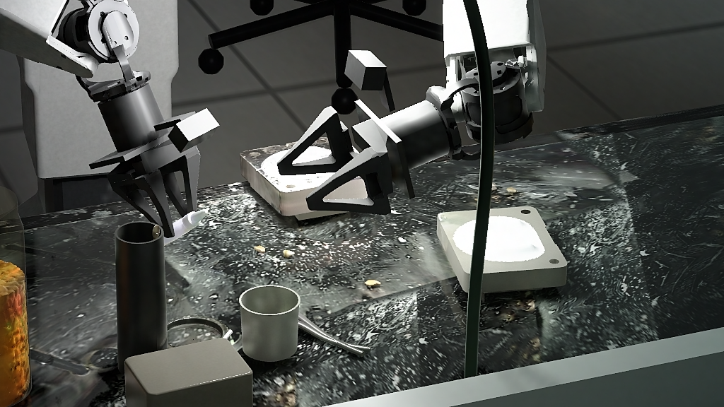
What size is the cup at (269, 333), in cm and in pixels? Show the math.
True span ≈ 7.8 cm
Edge pixels: (269, 285), (269, 361)
Span in pixels = 361 - 285 = 76 px
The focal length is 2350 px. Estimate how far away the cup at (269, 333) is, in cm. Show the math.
Depth = focal length · true span / span in pixels = 2350 · 7.8 / 76 = 241.2 cm
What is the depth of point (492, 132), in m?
2.07
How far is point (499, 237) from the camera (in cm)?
247.4
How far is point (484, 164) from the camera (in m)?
2.08
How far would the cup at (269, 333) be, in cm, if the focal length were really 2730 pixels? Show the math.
Depth = focal length · true span / span in pixels = 2730 · 7.8 / 76 = 280.2 cm
